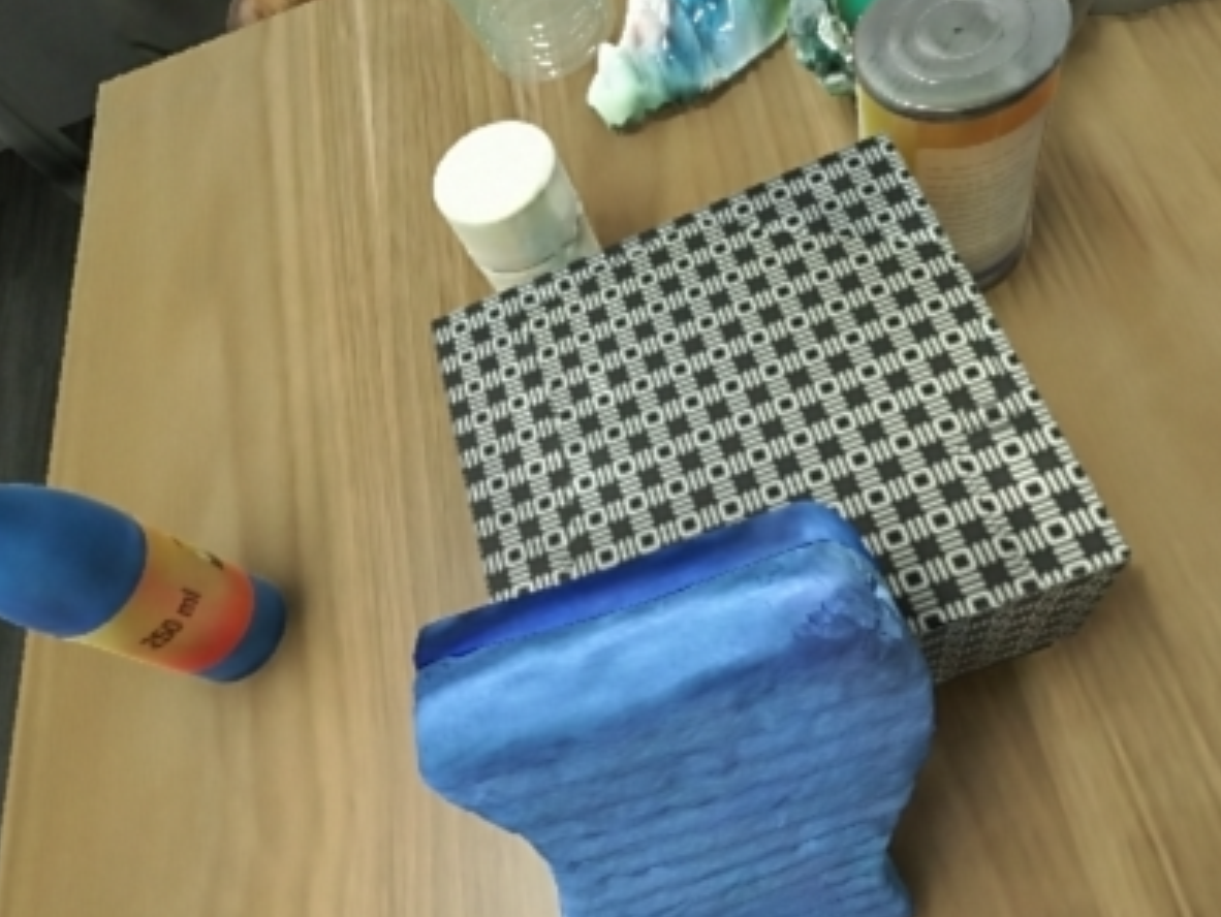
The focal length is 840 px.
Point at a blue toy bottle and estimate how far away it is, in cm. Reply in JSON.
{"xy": [175, 596], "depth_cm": 20.7}
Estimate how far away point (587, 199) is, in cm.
27.9
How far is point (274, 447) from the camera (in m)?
0.270
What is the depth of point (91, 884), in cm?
22.9
